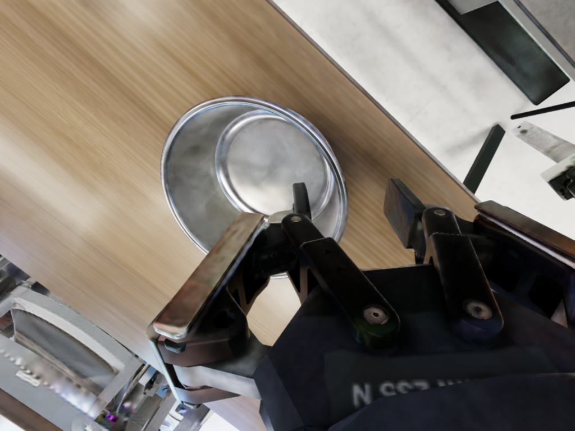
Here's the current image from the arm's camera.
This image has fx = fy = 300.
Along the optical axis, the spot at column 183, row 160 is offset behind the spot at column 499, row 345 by 12.6 centimetres.
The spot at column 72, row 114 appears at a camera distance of 24.9 centimetres.
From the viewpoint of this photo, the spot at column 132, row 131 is 23.9 centimetres away.
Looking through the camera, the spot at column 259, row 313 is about 30.3 centimetres away.
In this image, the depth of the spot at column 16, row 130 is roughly 27.8 centimetres.
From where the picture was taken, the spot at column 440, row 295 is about 8.6 centimetres away.
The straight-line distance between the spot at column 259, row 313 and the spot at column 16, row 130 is 28.7 centimetres.
